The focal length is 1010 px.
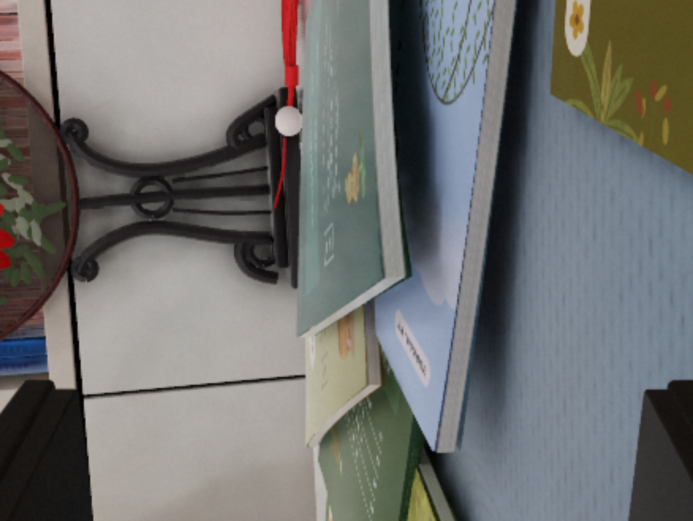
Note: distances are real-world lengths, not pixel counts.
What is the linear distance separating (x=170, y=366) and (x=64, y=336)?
84 millimetres

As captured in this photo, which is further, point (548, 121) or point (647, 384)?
point (548, 121)

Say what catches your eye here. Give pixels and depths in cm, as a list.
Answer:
- teal book (350, 273): 35.2 cm
- black fan stand (284, 228): 76.0 cm

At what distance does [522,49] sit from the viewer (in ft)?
0.922

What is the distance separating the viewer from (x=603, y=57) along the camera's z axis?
0.702ft

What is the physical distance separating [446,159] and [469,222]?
0.025 meters

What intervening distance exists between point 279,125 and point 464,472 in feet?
1.341

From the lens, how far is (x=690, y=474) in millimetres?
111

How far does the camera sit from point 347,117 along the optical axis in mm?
353

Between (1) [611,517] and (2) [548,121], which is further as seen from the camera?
(2) [548,121]

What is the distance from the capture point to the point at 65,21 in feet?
2.457

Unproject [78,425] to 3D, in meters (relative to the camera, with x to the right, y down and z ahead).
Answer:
(-0.034, 0.021, 0.130)

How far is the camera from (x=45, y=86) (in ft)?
2.466

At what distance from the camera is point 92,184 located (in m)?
0.766

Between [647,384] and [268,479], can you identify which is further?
[268,479]

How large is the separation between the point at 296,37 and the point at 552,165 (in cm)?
48.3

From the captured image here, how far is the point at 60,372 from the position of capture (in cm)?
77.8

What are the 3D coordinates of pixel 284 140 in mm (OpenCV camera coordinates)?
(-45, -87, 733)
